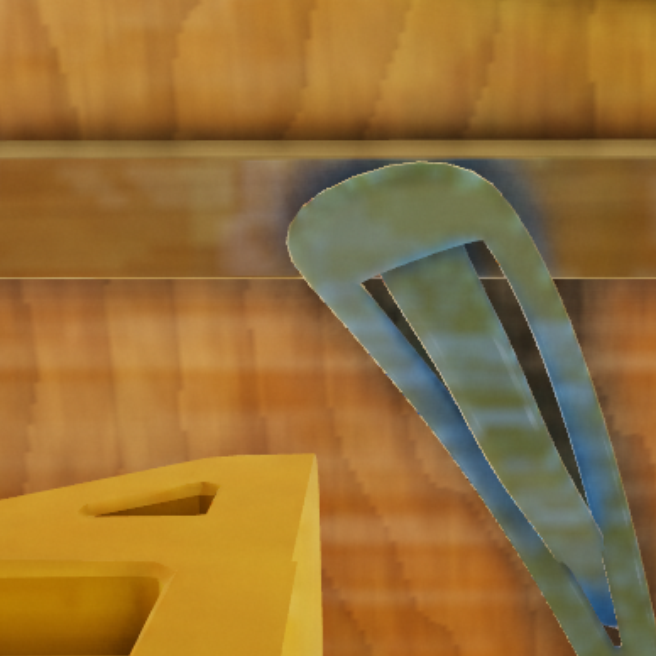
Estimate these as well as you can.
**Question:** Could you tell me how far apart point (650, 82) and the blue hair clip located at (401, 240) really are?
**Answer:** 1.9 centimeters.

**Question:** Quick check: how far is point (183, 161) from point (401, 173)?
**Answer:** 1.5 centimeters.

**Question:** Please tell me the depth of the blue hair clip located at (401, 240) as seen from the camera.
(A) 15.5 centimeters
(B) 9.3 centimeters
(C) 5.6 centimeters
(D) 3.4 centimeters
**Answer:** (B)

**Question:** how far away is point (462, 224) from point (626, 63)
**Answer:** 1.5 centimeters.

**Question:** How far from the camera would you say point (462, 224) is?
(A) 9.2 centimeters
(B) 17.0 centimeters
**Answer:** (A)

**Question:** How far away does point (83, 92) sit from the point where this was shot?
(A) 42.1 centimeters
(B) 20.2 centimeters
(C) 9.7 centimeters
**Answer:** (C)

**Question:** What's the length of the vector from point (540, 103) to point (83, 92)?
(A) 1.7 centimeters
(B) 0.6 centimeters
(C) 2.9 centimeters
(D) 1.0 centimeters
**Answer:** (C)

